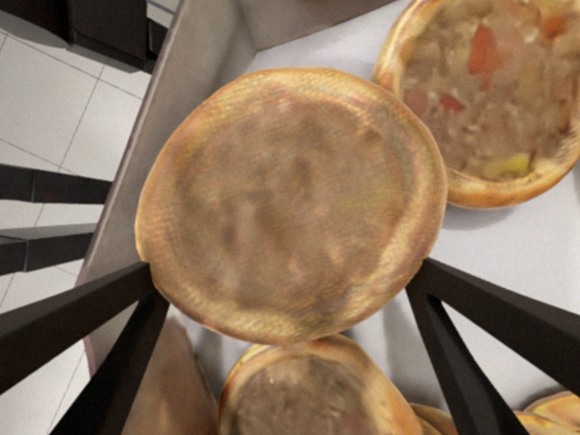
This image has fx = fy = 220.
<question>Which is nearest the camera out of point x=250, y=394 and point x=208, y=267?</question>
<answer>point x=208, y=267</answer>
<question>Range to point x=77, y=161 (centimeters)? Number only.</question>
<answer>119.4</answer>
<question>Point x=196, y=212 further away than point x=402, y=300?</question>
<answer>no</answer>
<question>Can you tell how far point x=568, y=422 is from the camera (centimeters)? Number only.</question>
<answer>11.0</answer>
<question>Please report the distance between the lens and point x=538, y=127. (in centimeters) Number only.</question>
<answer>9.8</answer>
